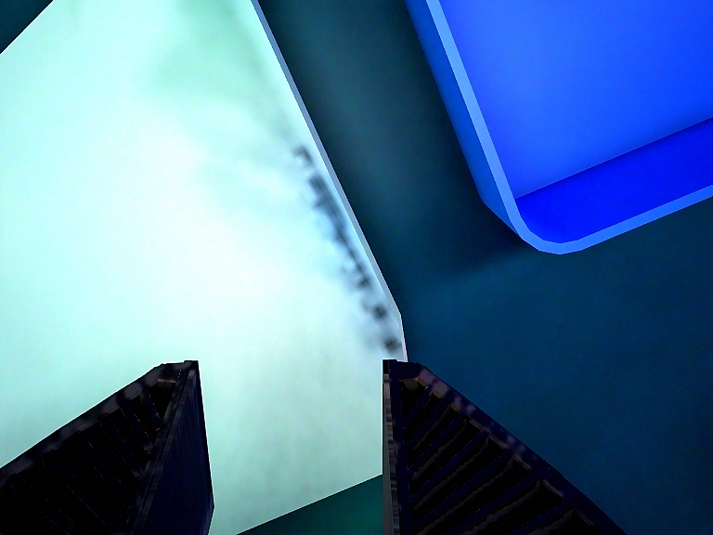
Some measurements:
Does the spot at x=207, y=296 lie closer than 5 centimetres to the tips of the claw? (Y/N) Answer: N
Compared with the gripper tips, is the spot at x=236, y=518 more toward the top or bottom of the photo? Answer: bottom
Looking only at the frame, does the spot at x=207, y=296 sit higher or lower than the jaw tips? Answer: higher
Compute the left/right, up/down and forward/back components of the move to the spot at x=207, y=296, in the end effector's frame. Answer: 3.1 centimetres left / 3.1 centimetres down / 8.5 centimetres forward
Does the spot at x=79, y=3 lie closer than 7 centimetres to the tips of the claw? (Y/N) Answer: N
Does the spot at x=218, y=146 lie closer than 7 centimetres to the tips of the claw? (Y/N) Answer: N
